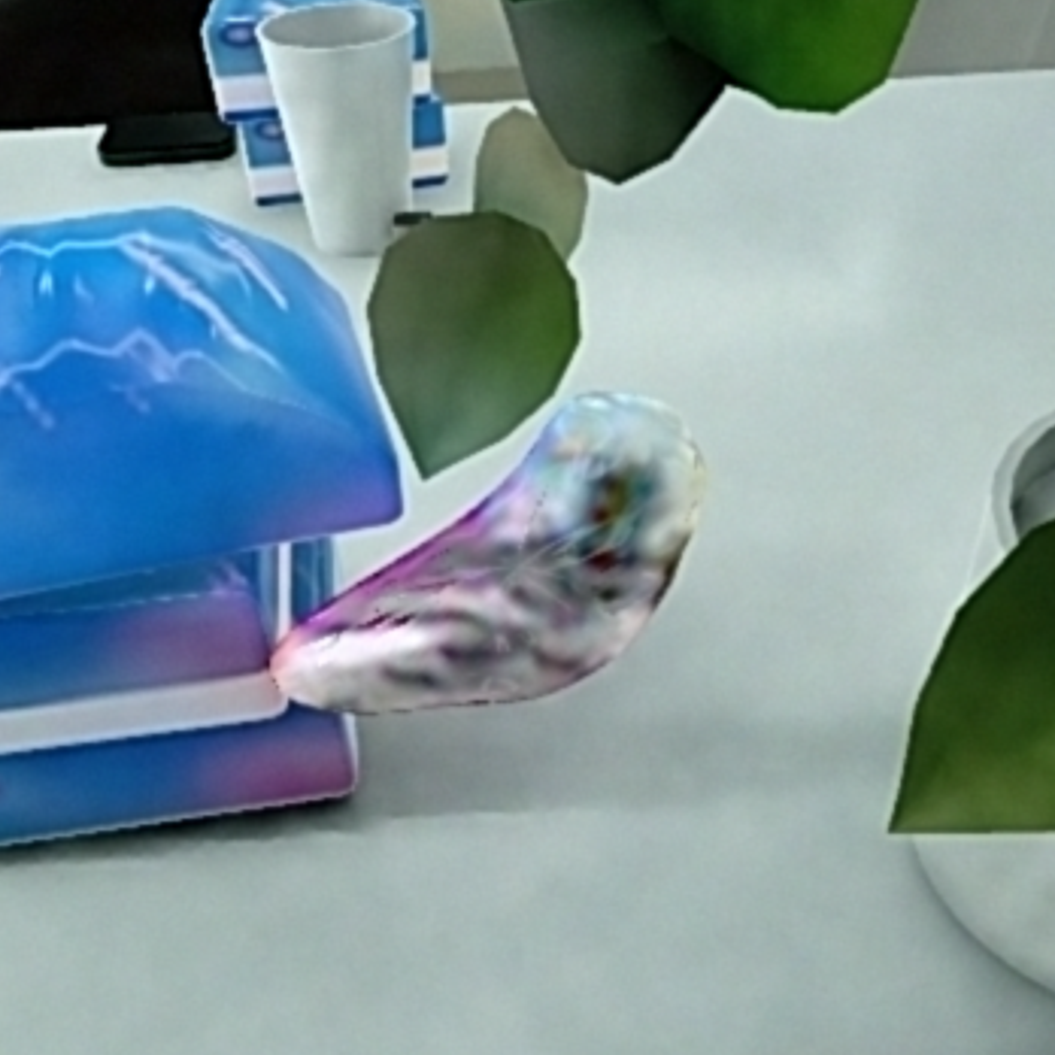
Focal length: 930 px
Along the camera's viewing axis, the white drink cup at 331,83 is 0.502m out.
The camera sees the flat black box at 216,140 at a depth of 0.692m.
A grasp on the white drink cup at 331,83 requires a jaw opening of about 0.072m.
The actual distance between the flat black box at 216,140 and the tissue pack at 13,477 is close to 0.587m.
